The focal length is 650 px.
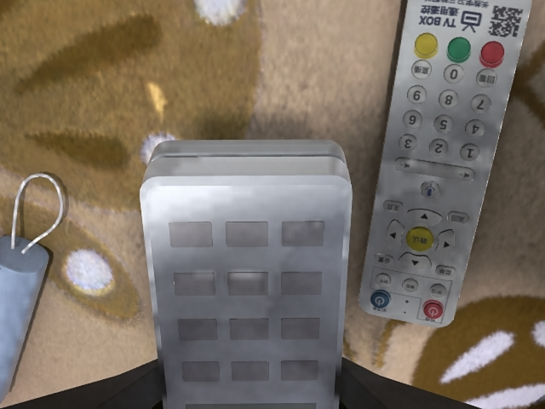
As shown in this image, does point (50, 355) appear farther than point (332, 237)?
Yes

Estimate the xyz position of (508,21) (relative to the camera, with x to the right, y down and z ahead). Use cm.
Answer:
(8.4, -6.5, 23.0)

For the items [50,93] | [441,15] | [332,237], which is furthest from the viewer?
[50,93]

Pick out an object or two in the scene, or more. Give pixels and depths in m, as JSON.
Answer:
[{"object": "white rectangular block", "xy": [240, 340], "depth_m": 0.166}, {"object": "white tv remote", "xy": [420, 277], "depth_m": 0.281}, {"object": "light blue cylinder", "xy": [15, 312], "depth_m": 0.340}]

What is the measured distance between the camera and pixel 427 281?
28.1 cm

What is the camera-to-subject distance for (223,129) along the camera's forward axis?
0.966 ft

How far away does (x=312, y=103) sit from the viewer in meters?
0.278

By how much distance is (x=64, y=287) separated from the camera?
1.184ft

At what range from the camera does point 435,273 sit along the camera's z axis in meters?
0.278

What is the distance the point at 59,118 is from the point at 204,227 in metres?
0.188

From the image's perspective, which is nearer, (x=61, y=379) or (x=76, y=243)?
(x=76, y=243)

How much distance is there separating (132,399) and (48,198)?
20.7cm

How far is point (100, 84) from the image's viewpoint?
0.297 meters

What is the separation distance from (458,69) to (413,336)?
142mm

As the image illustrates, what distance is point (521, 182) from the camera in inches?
11.15

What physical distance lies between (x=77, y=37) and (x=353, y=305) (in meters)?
0.179

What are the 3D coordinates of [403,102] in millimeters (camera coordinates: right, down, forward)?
(51, -39, 251)

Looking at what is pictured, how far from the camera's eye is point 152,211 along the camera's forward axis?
14.8cm
